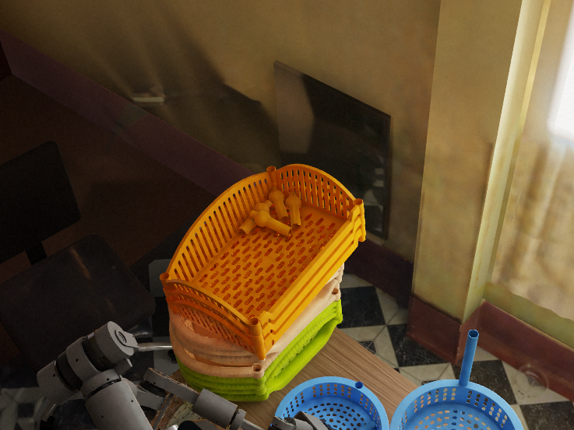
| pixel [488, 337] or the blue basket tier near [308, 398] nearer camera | The blue basket tier near [308, 398] |
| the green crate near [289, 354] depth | 2.25 m |
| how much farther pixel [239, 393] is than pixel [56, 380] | 0.65 m |
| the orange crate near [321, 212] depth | 2.25 m |
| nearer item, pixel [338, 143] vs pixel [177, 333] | Pixel [177, 333] |
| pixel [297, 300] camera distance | 2.04 m |
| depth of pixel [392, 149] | 2.82 m |
